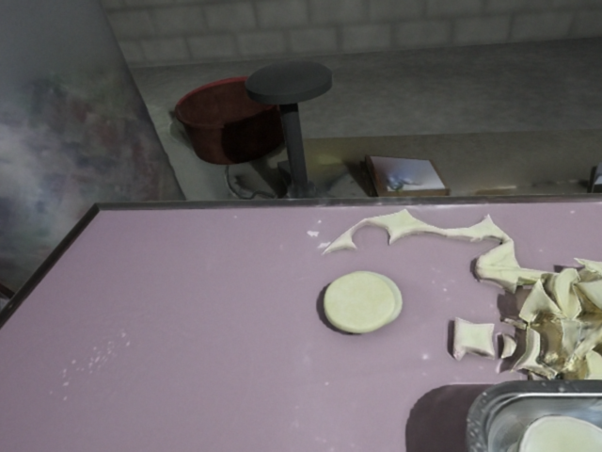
depth of the surface at (58, 190)
In m, please. No need to be exact.
1.21 m.
Give the depth of the pale dough offcut strip at (499, 265) relative to the camera. In m, please. No need to be exact.
0.42 m.
I need the depth offset of the surface at (115, 225) relative to the pale dough round at (366, 298), please. In m, please. No need to be exact.
0.19 m.
